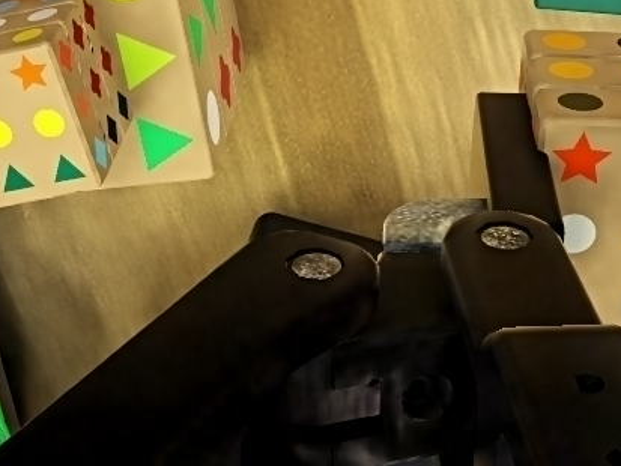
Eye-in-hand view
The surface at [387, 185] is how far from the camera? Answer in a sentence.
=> Along the camera's viewing axis, the surface at [387, 185] is 0.327 m out.
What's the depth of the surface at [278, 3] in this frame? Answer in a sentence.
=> In camera coordinates, the surface at [278, 3] has a depth of 0.305 m.
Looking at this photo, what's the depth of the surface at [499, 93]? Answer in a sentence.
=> The surface at [499, 93] has a depth from the camera of 0.165 m.
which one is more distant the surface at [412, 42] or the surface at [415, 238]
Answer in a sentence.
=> When the surface at [412, 42] and the surface at [415, 238] are compared by camera distance, the farther is the surface at [412, 42].
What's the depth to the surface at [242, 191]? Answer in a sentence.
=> The distance between the camera and the surface at [242, 191] comes out to 0.332 m.
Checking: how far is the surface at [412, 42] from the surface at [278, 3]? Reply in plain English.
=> Straight-line distance, the surface at [412, 42] to the surface at [278, 3]: 0.033 m.
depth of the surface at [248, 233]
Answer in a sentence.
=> In this image, the depth of the surface at [248, 233] is roughly 0.338 m.
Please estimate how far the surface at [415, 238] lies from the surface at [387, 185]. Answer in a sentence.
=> The estimated distance from the surface at [387, 185] to the surface at [415, 238] is 0.190 m.
